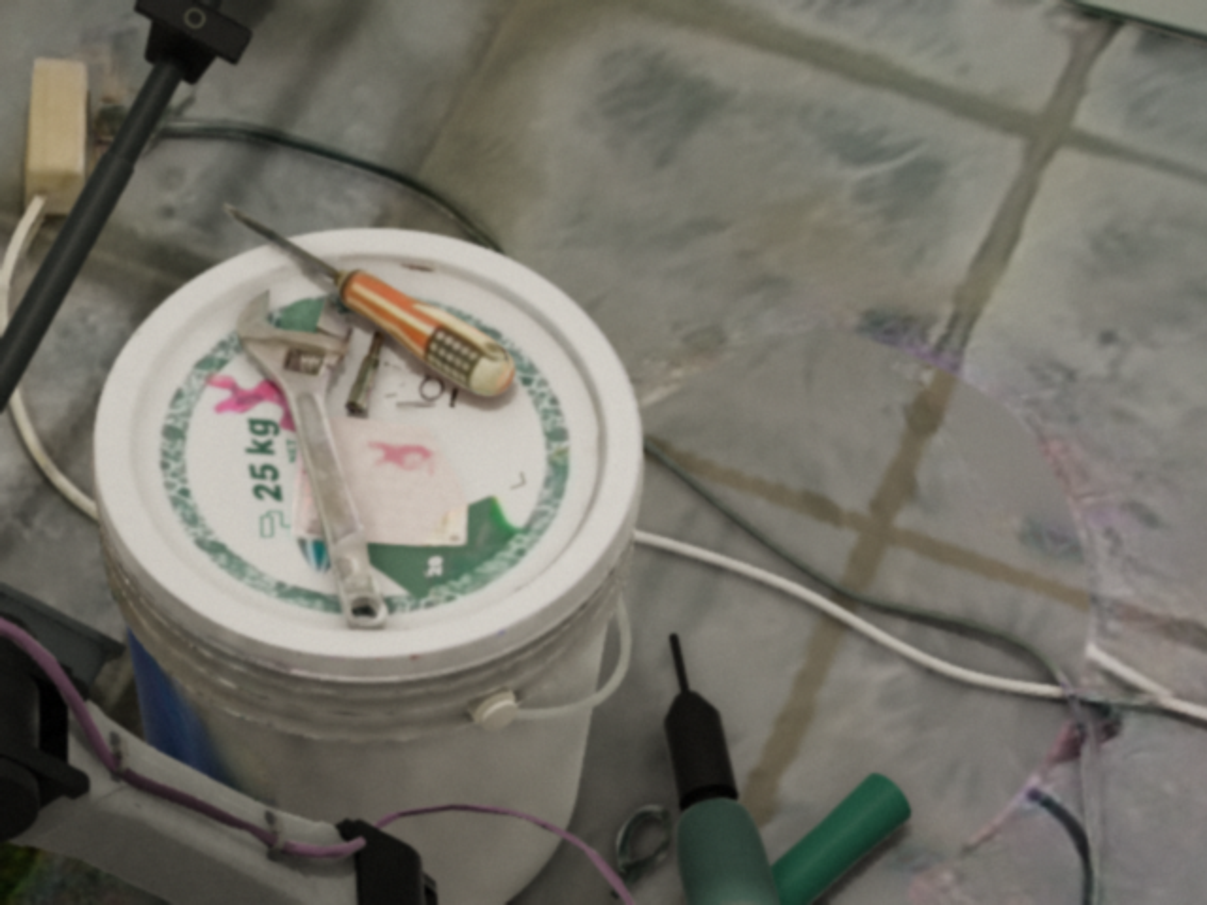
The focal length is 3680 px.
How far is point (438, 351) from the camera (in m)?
2.08
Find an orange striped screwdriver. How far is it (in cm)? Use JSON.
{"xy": [451, 353], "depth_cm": 207.7}
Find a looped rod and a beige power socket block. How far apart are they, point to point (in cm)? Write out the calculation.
Looped rod: at (642, 866), depth: about 228.3 cm
Beige power socket block: at (49, 148), depth: about 254.7 cm
Offset across the image: about 62.6 cm
Depth offset = 254.7 - 228.3 = 26.4 cm
Distance = sqrt(offset across the image^2 + depth offset^2) = sqrt(62.6^2 + 26.4^2) = 67.9 cm
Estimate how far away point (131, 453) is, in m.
2.04
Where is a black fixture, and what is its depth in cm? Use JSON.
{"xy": [193, 25], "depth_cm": 228.1}
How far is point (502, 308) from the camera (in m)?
2.13
